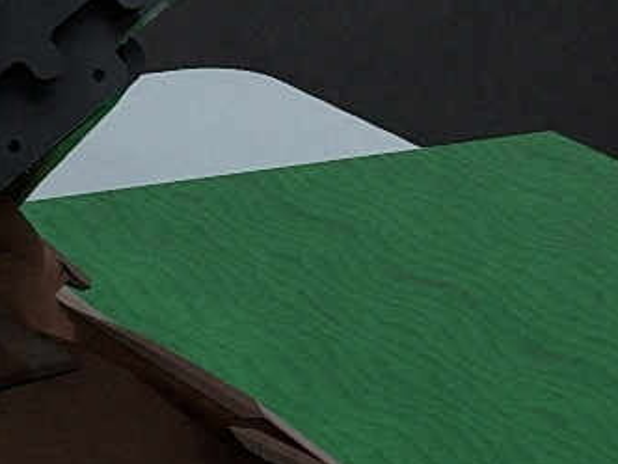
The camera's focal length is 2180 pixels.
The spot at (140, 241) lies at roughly 66 centimeters from the camera.
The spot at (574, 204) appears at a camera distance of 71 centimeters.
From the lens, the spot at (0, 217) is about 45 centimeters away.
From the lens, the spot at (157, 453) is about 51 centimeters away.
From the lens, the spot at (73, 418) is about 53 centimeters away.
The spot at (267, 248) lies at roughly 66 centimeters from the camera.
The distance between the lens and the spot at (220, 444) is 51 centimeters.
